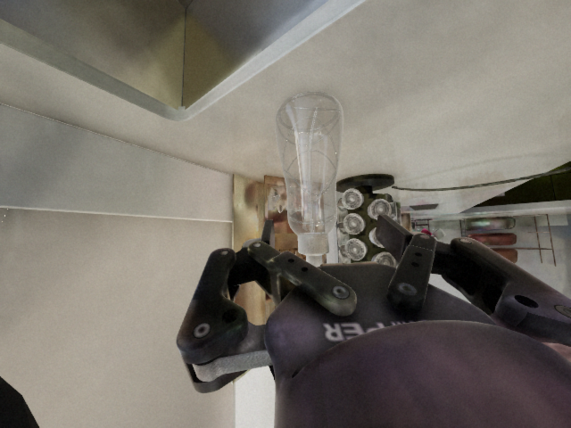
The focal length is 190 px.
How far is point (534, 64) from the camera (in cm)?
15.9
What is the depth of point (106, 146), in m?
0.25
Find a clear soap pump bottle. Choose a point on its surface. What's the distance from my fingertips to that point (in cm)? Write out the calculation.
Where the fingertips would meet: pixel (322, 220), depth ~ 17.1 cm
Clear soap pump bottle: pixel (318, 128), depth ~ 17.2 cm
Forward = object depth - fingertip depth = 17.2 - 17.1 = 0.1 cm
Right of the fingertips ~ -0.3 cm
Down from the fingertips ~ -8.3 cm
Straight-line distance = sqrt(forward**2 + right**2 + down**2) = sqrt(0.1**2 + (-0.3)**2 + (-8.3)**2) = 8.3 cm
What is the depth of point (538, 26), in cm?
12.9
